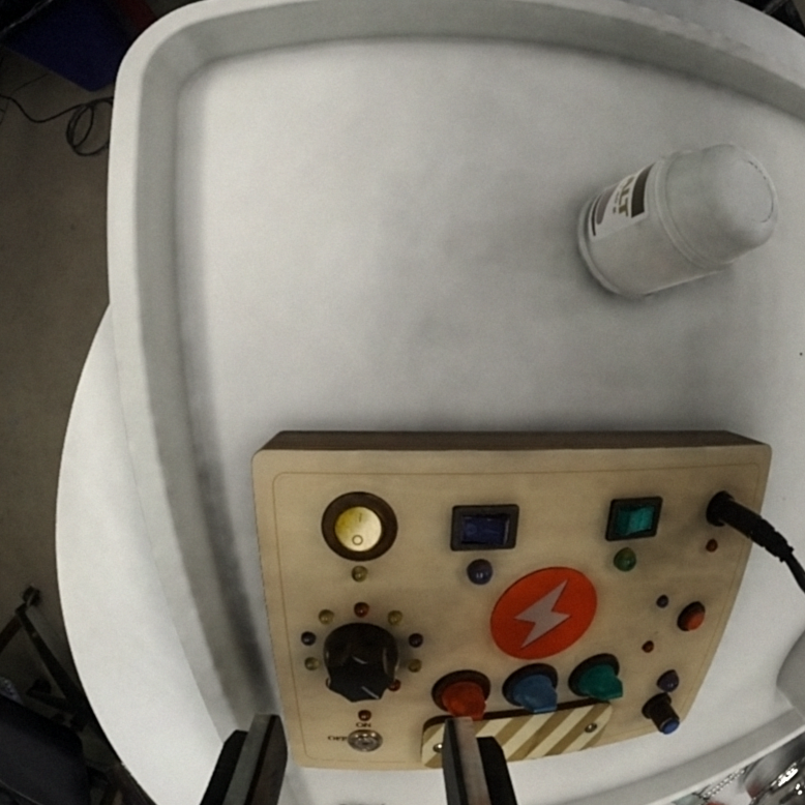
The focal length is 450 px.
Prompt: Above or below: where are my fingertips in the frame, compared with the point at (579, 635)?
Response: The fingertips appear below the point at (579, 635) in the frame.

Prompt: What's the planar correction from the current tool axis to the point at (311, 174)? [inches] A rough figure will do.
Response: You'd move 1 inch left and 7 inches up.

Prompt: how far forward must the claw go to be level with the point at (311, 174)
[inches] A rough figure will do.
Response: 3 inches in the pointing direction.

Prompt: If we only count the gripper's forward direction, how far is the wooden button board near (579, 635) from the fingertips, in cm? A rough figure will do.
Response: The wooden button board near (579, 635): 4 centimeters.

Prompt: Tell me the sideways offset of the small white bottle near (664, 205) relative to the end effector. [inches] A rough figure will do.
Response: Close to 3 inches right.

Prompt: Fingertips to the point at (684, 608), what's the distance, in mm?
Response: Looks like 132 millimeters.

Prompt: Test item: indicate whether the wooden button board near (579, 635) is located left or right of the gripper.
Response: Right for the wooden button board near (579, 635).

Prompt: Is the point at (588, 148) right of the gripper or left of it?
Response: I'm going with right.

